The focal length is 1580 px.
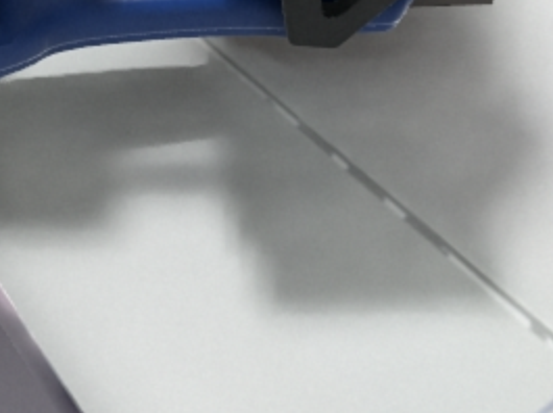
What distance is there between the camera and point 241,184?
44.2cm

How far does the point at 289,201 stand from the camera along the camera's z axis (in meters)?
0.441

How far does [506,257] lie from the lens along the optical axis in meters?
0.439

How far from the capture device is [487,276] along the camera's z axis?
434 mm

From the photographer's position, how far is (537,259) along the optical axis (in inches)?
17.33

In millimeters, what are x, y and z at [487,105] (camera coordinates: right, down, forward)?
(63, -30, 476)

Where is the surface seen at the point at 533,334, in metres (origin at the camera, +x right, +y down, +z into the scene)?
(0.067, 0.034, 0.423)

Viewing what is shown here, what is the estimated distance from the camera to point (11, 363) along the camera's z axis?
1.209ft

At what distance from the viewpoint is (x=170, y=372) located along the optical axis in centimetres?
39.9

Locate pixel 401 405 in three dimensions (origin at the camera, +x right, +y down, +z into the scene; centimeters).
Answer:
(3.1, 5.0, 40.3)

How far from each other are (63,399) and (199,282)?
6.5 centimetres

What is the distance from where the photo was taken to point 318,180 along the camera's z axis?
44.7 cm

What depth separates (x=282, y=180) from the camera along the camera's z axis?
445 millimetres
